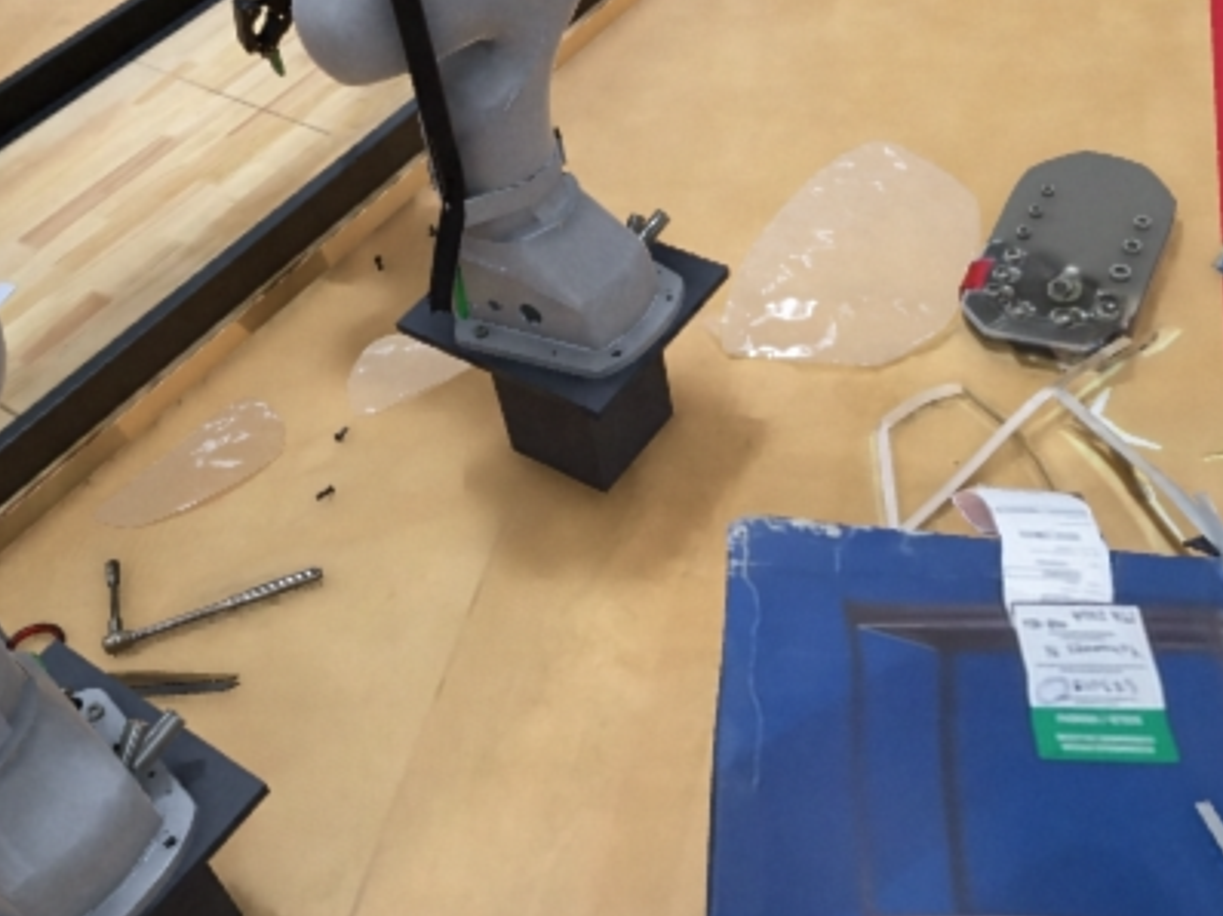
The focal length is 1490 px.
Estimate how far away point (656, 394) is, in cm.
146.7
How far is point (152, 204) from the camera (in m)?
1.836
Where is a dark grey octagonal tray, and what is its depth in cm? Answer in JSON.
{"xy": [1046, 311], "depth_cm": 151.9}
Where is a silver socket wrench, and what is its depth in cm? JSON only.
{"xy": [109, 643], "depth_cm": 136.7}
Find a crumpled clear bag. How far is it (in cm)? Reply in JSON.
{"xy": [895, 265], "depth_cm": 160.6}
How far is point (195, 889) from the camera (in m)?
1.107
